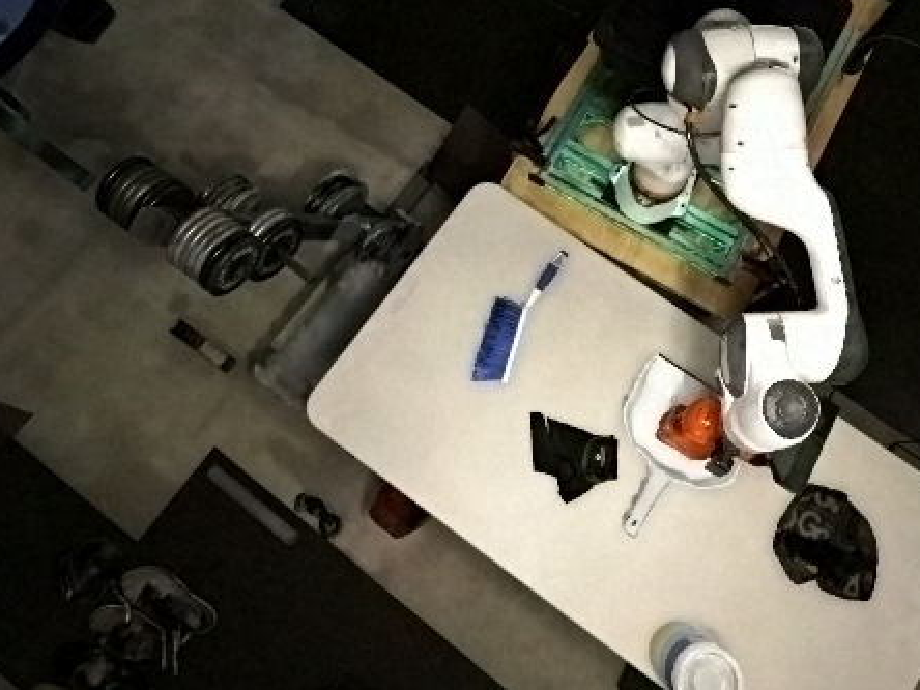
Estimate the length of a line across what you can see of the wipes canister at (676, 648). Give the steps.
Actual size ~ 11.1 cm
Opposite edges: (659, 679), (690, 623)
Size in the image = sqrt((690 - 659)**2 + (679 - 623)**2) = 64 px
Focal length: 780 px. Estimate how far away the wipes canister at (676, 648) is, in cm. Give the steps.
Depth = focal length * actual size / size in the image = 780 * 11.1 / 64 = 135.3 cm
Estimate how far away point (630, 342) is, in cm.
156.3
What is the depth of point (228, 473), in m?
2.296
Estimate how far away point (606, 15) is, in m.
1.684
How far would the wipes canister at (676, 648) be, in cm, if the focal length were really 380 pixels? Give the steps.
Depth = focal length * actual size / size in the image = 380 * 11.1 / 64 = 65.9 cm
